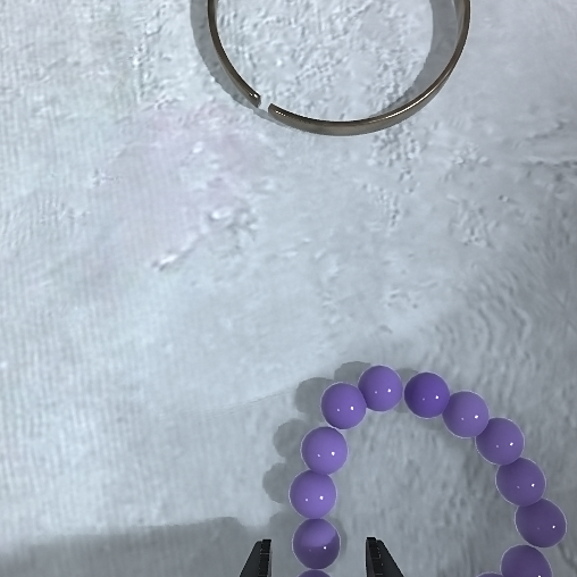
Tell which is farther away: the purple bead bracelet at 473,415 or the spot at 70,68.
the spot at 70,68
Which is more close to camera, the spot at 560,31 or the spot at 364,555?
the spot at 364,555
How far away does the spot at 339,55 sit from the point where this was shot? Measure in centimeters.
roughly 14.2 centimetres
Not the pixel distance, the real one: how far is the purple bead bracelet at 473,415 from the spot at 70,68? Measure in centimeters.
roughly 12.5 centimetres
How much is the distance from the spot at 364,555 to the spot at 339,55? Measure in centimeters.
roughly 11.9 centimetres
